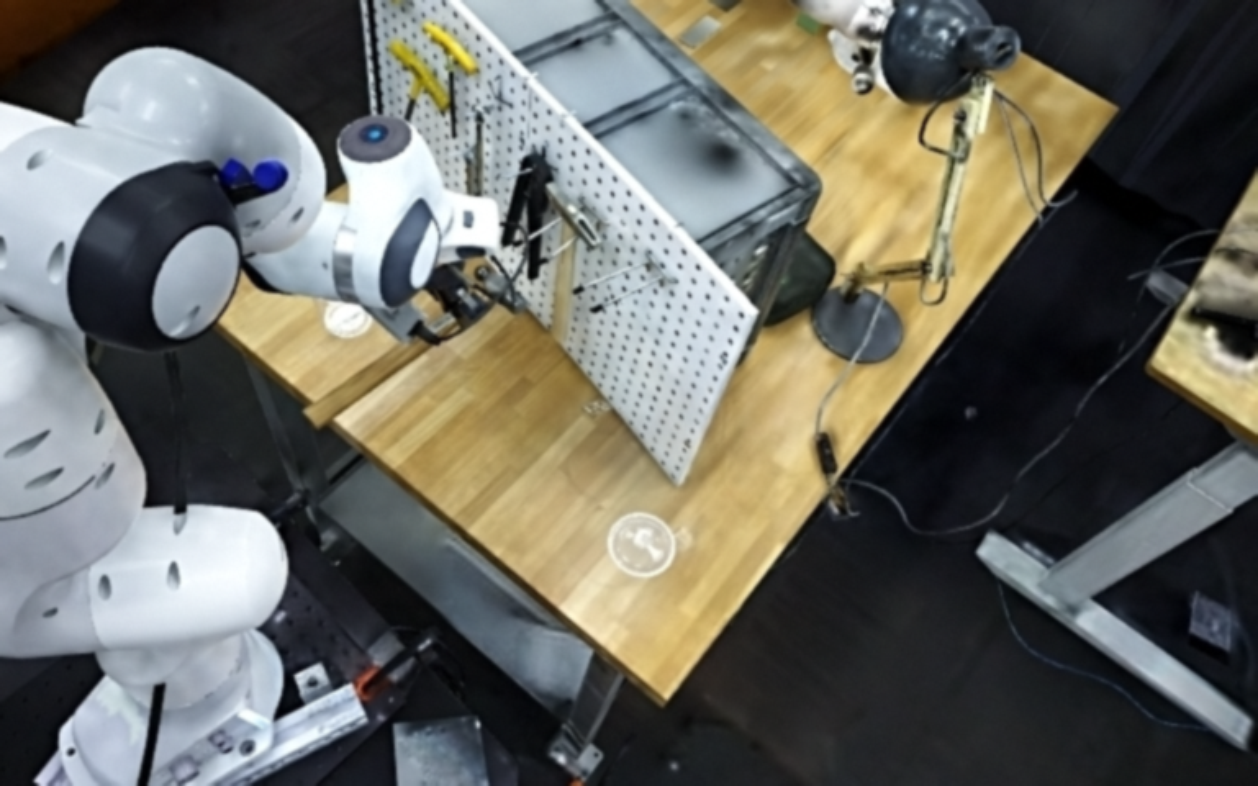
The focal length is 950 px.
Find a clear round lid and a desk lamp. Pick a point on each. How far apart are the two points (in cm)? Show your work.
Clear round lid: pixel (633, 551), depth ≈ 125.8 cm
Desk lamp: pixel (942, 31), depth ≈ 119.6 cm
Difference across the image ≈ 77.2 cm
Depth difference = 125.8 - 119.6 = 6.2 cm
Total distance = sqrt(difference across the image^2 + depth difference^2) = sqrt(77.2^2 + 6.2^2) = 77.4 cm
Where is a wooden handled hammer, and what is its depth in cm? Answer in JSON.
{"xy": [562, 271], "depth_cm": 121.8}
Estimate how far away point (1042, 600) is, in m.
2.10
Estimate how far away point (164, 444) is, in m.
2.06
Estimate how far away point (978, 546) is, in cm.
219.9
